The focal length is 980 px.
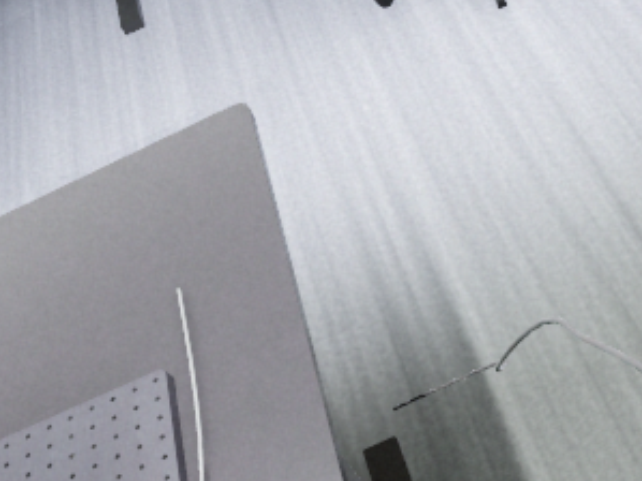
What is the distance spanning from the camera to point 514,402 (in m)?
1.87

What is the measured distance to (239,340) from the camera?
107.1 centimetres

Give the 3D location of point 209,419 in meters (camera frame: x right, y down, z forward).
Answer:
(-0.113, 0.184, 1.014)

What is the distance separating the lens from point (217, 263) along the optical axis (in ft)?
3.82

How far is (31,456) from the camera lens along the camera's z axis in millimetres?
1062

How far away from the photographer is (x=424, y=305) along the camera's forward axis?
6.951 ft

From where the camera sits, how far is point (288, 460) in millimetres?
941

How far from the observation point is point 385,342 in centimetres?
209.5

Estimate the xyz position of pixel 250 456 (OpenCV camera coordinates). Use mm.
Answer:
(-69, 212, 963)

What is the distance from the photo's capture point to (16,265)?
1310mm

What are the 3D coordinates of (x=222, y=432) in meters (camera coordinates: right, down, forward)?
(-0.099, 0.195, 0.996)

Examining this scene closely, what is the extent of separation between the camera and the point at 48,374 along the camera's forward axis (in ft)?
3.78
